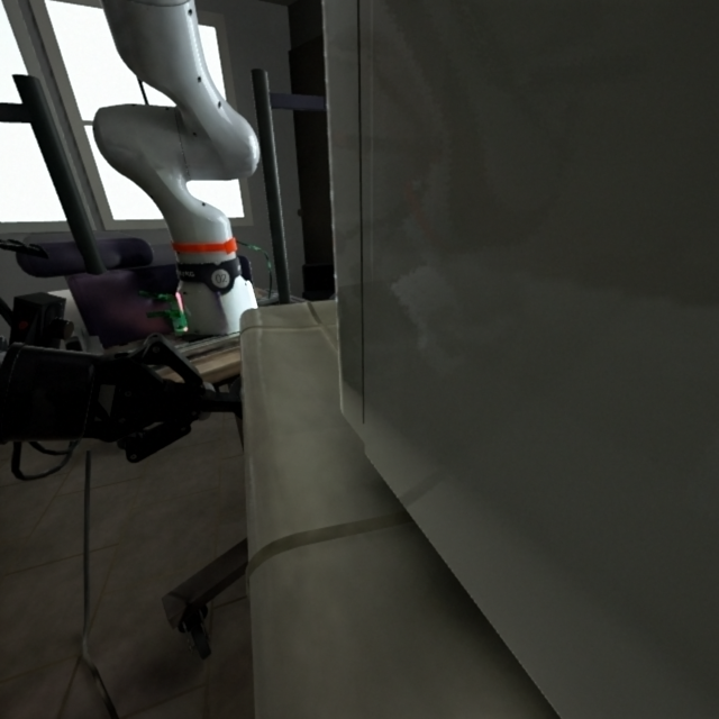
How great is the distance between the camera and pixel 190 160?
53.6 centimetres

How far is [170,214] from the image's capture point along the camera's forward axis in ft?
1.84

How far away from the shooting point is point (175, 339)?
670mm

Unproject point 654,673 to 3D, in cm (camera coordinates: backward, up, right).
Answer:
(-2.7, -2.6, 2.5)

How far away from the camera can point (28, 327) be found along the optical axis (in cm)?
27.4

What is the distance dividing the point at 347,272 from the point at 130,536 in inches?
56.02

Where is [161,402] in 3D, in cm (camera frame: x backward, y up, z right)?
(-29.2, -4.0, -18.2)

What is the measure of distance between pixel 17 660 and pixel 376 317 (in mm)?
1354

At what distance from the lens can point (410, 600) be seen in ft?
0.21

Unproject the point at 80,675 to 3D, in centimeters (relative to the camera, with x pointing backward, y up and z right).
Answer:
(-76.2, -75.9, -67.0)

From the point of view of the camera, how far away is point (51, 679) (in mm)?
757

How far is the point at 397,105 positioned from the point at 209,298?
663mm

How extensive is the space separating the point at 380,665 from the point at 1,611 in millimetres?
1453

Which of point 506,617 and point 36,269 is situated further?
point 36,269

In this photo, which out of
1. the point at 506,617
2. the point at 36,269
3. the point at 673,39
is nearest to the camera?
the point at 673,39

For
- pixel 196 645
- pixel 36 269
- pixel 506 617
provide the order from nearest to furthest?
pixel 506 617 → pixel 36 269 → pixel 196 645

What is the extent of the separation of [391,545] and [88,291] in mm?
811

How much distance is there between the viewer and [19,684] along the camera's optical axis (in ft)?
2.46

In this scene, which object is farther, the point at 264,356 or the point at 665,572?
the point at 264,356

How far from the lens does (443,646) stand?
0.06 meters

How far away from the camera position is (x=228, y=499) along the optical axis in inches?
47.91

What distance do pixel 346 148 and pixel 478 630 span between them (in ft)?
0.31

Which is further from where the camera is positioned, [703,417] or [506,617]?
[506,617]
